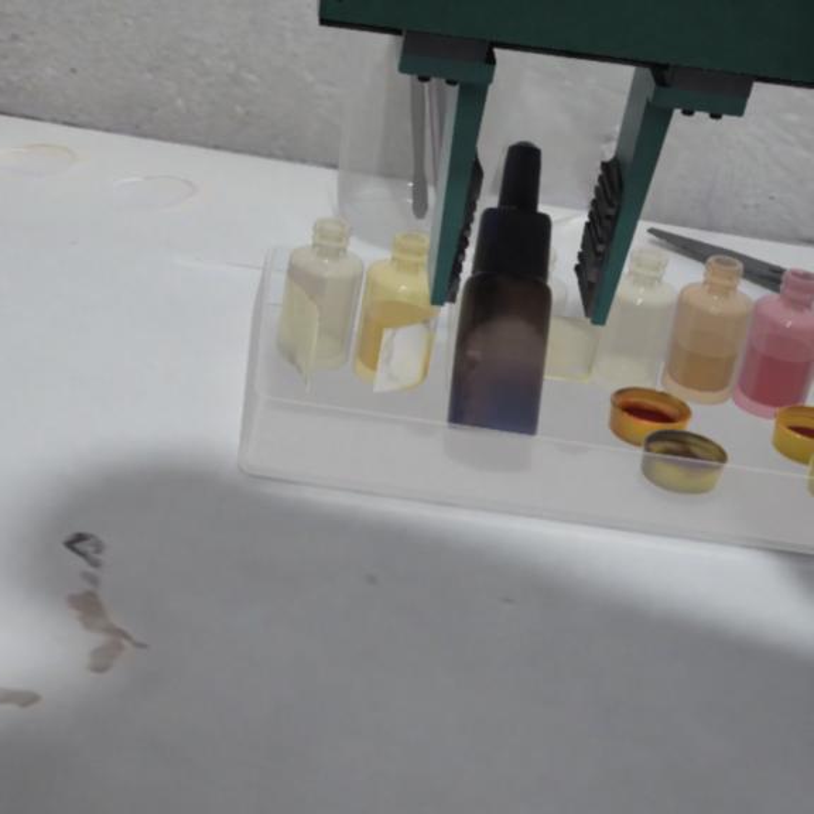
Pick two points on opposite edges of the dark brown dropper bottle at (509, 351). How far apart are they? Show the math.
True size ≈ 2.9 cm
Edges: (455, 345), (546, 356)
Apparent size = √((546 - 455)² + (356 - 345)²) = 92 px
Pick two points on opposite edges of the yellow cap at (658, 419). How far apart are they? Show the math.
True size ≈ 2.6 cm
Edges: (609, 410), (688, 426)
Apparent size = √((688 - 609)² + (426 - 410)²) = 81 px
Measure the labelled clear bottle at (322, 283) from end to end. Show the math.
True size ≈ 5.5 cm
Edges: (305, 381), (335, 217)
Apparent size = √((335 - 305)² + (381 - 217)²) = 167 px
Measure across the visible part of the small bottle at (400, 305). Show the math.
True size ≈ 5.2 cm
Edges: (387, 391), (413, 232)
Apparent size = √((413 - 387)² + (391 - 232)²) = 161 px
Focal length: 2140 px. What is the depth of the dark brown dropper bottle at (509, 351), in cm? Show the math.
Distance from the camera = focal length × true size / apparent size = 2140 × 2.9 / 92 = 67.5 cm
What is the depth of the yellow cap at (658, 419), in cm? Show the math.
Distance from the camera = focal length × true size / apparent size = 2140 × 2.6 / 81 = 68.7 cm
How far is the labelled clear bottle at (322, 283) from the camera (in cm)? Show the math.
Distance from the camera = focal length × true size / apparent size = 2140 × 5.5 / 167 = 70.5 cm
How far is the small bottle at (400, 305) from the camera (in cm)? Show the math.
Distance from the camera = focal length × true size / apparent size = 2140 × 5.2 / 161 = 69.1 cm
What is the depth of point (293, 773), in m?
0.515
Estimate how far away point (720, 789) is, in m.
0.534
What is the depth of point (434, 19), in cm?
58.9
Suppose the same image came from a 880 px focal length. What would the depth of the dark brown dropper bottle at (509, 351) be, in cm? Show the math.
Distance from the camera = focal length × true size / apparent size = 880 × 2.9 / 92 = 27.7 cm
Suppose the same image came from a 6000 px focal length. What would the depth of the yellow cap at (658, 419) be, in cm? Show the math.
Distance from the camera = focal length × true size / apparent size = 6000 × 2.6 / 81 = 192.6 cm
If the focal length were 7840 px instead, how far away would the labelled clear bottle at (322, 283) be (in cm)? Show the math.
Distance from the camera = focal length × true size / apparent size = 7840 × 5.5 / 167 = 258.2 cm
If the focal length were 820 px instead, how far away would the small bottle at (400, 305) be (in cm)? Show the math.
Distance from the camera = focal length × true size / apparent size = 820 × 5.2 / 161 = 26.5 cm
